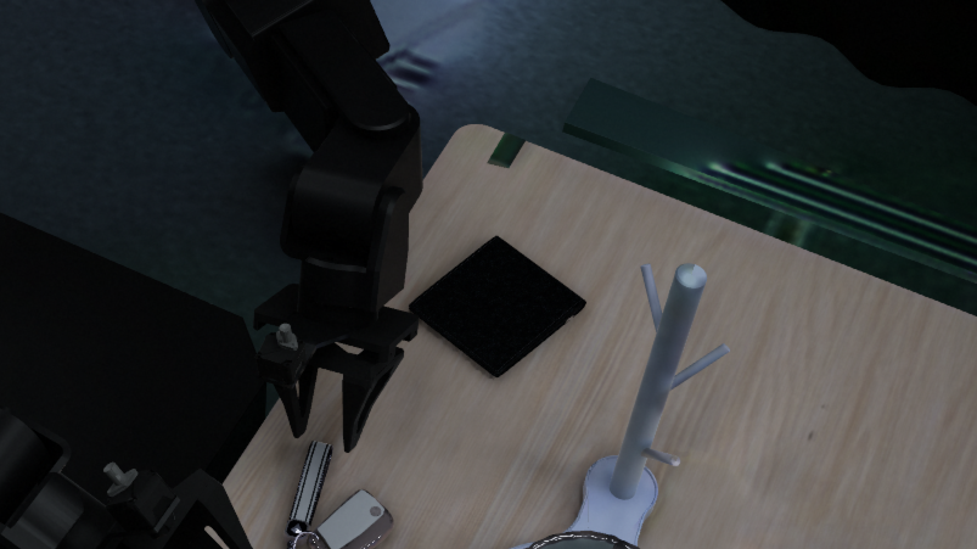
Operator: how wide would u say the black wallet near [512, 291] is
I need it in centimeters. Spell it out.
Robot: Ten centimetres
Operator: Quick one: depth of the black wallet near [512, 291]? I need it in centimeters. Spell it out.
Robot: One hundred forty-three centimetres
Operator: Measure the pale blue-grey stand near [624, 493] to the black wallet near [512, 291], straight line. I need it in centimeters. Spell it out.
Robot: Twenty-one centimetres
